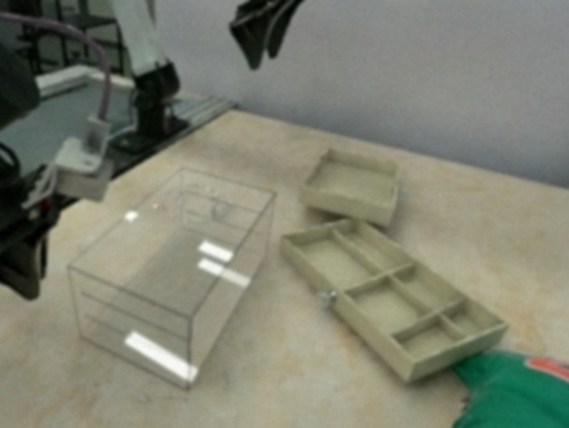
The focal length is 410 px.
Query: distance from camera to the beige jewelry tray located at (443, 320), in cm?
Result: 50.7
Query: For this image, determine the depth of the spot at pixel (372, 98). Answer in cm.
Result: 99.5
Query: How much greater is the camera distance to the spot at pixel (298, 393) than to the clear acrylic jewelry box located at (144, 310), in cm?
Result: 7.2
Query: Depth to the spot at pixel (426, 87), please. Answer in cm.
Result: 94.9
